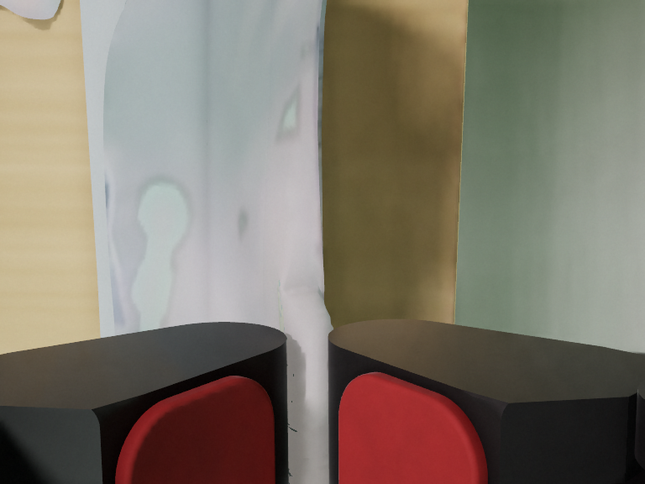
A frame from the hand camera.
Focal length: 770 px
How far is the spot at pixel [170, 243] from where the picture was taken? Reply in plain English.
Relative to the camera, the spot at pixel [170, 243] sits at a depth of 20.8 cm.
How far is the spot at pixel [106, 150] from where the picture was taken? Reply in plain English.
Relative to the camera, the spot at pixel [106, 150] sits at a depth of 20.8 cm.
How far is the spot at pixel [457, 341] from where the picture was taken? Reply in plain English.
Relative to the camera, the spot at pixel [457, 341] sits at a depth of 12.8 cm.
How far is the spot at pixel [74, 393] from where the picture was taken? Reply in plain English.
Relative to the camera, the spot at pixel [74, 393] sits at a depth of 10.4 cm.
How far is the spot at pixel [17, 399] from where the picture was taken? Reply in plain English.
Relative to the camera, the spot at pixel [17, 399] sits at a depth of 10.2 cm.
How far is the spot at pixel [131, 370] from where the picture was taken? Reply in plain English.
Relative to the camera, the spot at pixel [131, 370] sits at a depth of 11.4 cm.
